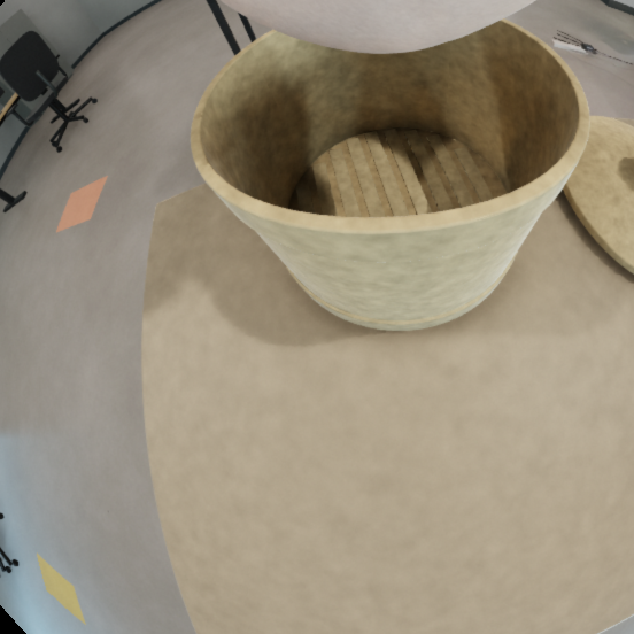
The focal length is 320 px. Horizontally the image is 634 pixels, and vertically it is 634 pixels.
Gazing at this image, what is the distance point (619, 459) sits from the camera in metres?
0.097

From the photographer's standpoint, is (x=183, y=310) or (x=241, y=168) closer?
(x=241, y=168)

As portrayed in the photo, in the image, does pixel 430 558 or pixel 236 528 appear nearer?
pixel 430 558

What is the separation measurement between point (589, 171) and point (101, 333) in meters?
1.541

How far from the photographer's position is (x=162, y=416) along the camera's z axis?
0.566 ft

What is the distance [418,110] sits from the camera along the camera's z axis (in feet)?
0.503

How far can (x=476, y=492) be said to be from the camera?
119mm

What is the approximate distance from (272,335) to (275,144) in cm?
9.8

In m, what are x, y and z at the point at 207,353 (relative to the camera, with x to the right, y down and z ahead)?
(-0.062, 0.020, 0.174)

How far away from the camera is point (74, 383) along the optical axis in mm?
1186

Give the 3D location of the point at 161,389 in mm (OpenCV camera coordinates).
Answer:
(-95, 44, 177)

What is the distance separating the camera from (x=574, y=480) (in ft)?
0.341

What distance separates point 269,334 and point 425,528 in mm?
124

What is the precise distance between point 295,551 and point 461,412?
0.109 meters

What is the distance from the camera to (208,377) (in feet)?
0.557

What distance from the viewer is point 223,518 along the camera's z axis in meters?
0.148

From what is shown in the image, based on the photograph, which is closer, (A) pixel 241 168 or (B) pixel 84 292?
(A) pixel 241 168
